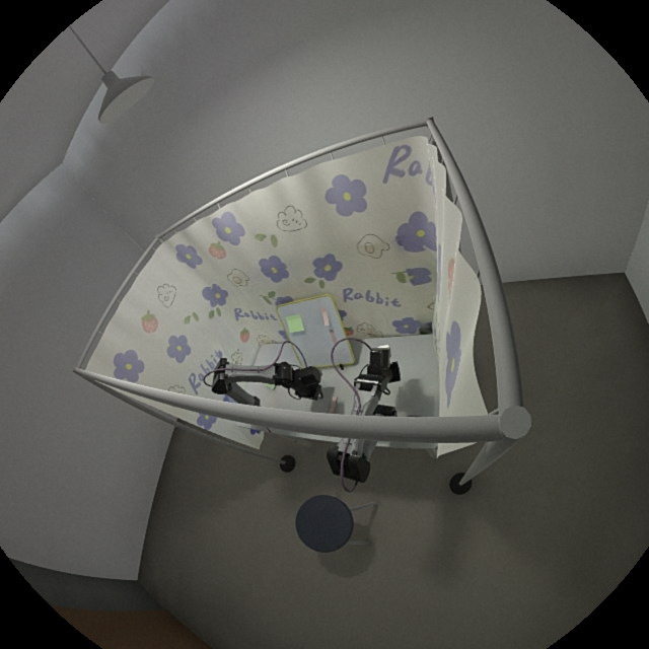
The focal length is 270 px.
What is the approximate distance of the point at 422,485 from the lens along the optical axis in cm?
138.4

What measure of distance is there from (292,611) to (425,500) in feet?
4.137

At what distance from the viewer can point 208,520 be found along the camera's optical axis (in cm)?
178.7

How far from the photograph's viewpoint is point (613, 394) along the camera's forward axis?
100.5 cm

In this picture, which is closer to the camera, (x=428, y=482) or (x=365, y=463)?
(x=365, y=463)

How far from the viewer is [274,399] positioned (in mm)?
1331

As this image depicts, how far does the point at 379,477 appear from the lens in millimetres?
1532

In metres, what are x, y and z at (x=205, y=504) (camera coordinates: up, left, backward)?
(-1.618, 1.071, -1.898)

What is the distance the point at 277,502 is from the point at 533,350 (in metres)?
2.150

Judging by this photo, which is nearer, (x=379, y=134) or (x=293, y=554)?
(x=379, y=134)

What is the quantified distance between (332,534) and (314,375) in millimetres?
848

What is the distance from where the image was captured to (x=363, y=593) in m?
1.071

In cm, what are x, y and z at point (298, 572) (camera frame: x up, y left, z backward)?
(-169.6, 17.7, -129.9)

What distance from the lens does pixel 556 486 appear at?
96.2 centimetres

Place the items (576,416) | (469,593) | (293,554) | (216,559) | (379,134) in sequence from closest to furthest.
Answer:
1. (379,134)
2. (469,593)
3. (576,416)
4. (293,554)
5. (216,559)

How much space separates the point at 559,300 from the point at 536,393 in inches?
32.00

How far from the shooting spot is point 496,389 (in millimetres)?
1497
